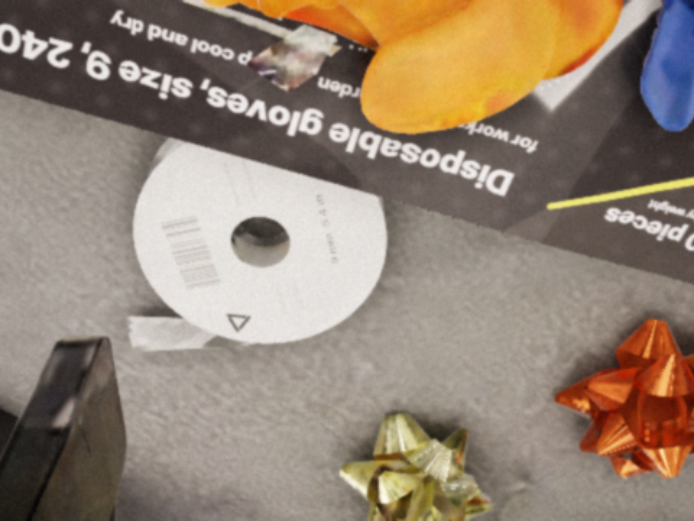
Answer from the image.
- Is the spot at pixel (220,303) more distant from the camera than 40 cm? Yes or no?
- no
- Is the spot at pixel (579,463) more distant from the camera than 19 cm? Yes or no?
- yes
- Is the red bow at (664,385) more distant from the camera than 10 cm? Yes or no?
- yes
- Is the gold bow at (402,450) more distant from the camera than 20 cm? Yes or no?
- yes
